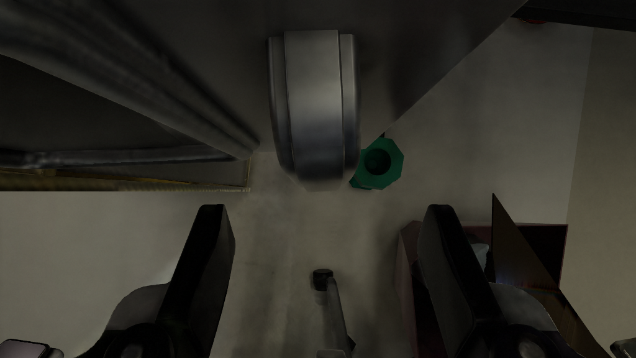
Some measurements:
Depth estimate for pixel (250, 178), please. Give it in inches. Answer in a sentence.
The image puts pixel (250, 178) at a depth of 38.9 inches.
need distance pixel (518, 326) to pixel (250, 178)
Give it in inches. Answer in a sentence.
Going straight from pixel (518, 326) to pixel (250, 178) covers 37.6 inches.
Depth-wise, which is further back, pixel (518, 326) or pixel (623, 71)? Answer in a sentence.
Ranking pixel (518, 326) and pixel (623, 71) by depth, the farther comes out as pixel (623, 71).
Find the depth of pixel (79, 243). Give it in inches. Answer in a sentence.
The z-distance from the camera to pixel (79, 243) is 38.5 inches.
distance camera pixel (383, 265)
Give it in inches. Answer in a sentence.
The estimated depth of pixel (383, 265) from the camera is 38.5 inches.
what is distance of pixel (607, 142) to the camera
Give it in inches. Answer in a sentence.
Pixel (607, 142) is at a depth of 39.2 inches.
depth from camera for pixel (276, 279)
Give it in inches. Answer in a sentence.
Pixel (276, 279) lies at roughly 38.4 inches from the camera.
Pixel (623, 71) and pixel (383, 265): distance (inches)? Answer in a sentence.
Between pixel (623, 71) and pixel (383, 265), the distance is 37.8 inches.
